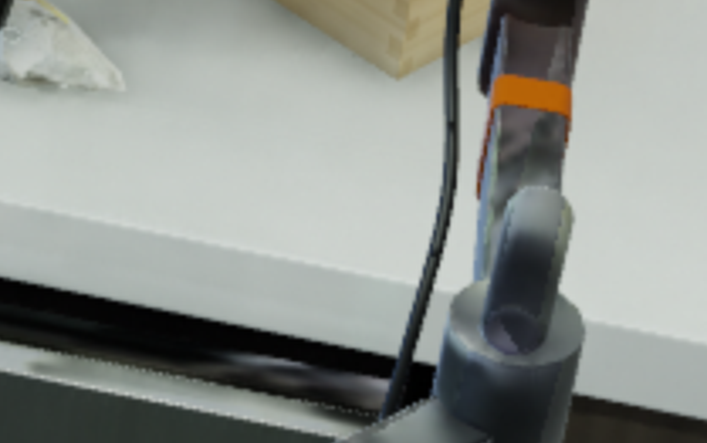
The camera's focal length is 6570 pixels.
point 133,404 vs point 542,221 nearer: point 542,221
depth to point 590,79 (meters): 2.73
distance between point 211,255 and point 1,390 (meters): 0.10
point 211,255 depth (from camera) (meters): 2.62
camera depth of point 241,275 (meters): 2.62
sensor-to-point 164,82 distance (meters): 2.69
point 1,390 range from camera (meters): 2.62
